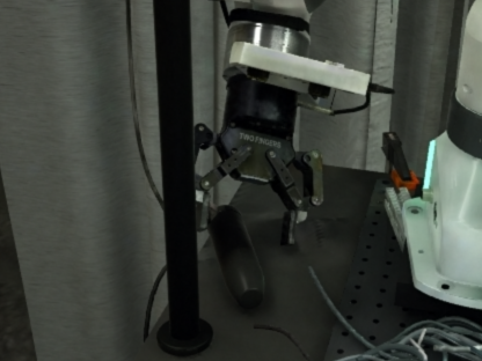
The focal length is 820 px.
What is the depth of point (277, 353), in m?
0.753
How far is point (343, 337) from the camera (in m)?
0.754
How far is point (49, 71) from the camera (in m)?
1.224
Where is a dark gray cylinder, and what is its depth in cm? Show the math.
Pixel: (247, 296)
Endpoints: (217, 259), (253, 247)
Size in the image = √((253 - 217)² + (259 - 247)²) = 38 px
True size ≈ 3.8 cm
Depth = focal length × true size / size in the image = 820 × 3.8 / 38 = 82.0 cm
